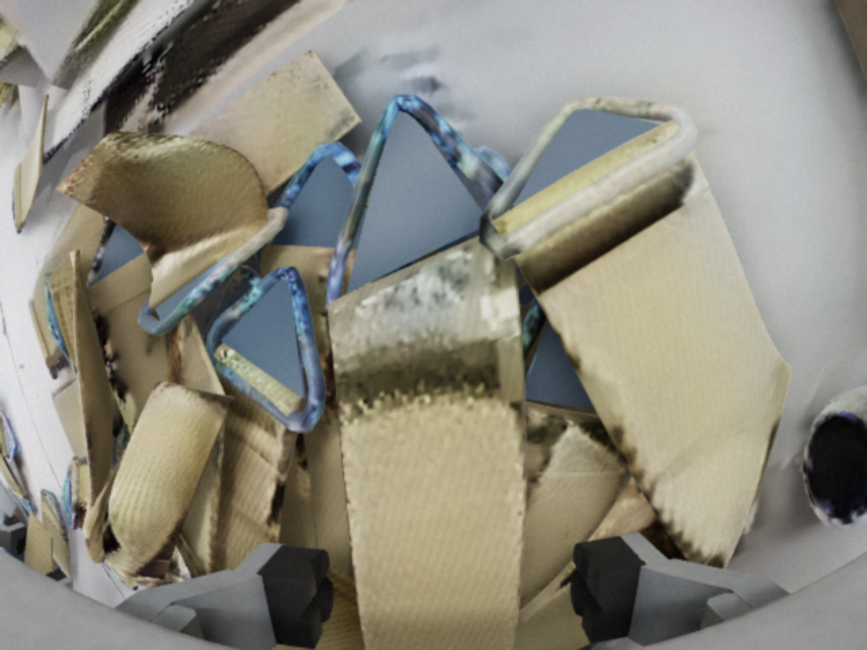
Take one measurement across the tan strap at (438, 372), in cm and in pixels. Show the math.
Actual size ≈ 3.8 cm
Endpoints: (334, 381), (524, 365)
Apparent size = √((524 - 334)² + (381 - 365)²) = 191 px
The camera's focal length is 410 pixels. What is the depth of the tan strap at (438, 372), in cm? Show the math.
Depth = focal length · actual size / apparent size = 410 · 3.8 / 191 = 8.2 cm
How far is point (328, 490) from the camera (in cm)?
10.1
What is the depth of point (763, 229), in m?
0.080
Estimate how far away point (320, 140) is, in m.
0.096
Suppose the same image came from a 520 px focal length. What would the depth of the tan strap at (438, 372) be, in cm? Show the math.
Depth = focal length · actual size / apparent size = 520 · 3.8 / 191 = 10.3 cm
